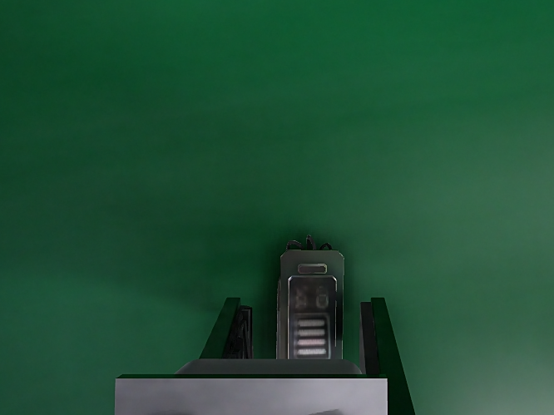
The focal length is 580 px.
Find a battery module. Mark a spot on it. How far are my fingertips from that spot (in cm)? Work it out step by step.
Where the fingertips would meet: at (306, 329), depth ≈ 16.6 cm
Battery module: at (321, 270), depth ≈ 17.0 cm
Forward = object depth − fingertip depth = 17.0 − 16.6 = 0.4 cm
Right of the fingertips ≈ 0.4 cm
Down from the fingertips ≈ -1.6 cm
Total distance = √(forward² + right² + down²) = √(0.4² + 0.4² + (-1.6)²) = 1.7 cm
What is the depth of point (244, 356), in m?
0.15
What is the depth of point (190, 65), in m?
0.18
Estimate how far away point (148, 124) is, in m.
0.18
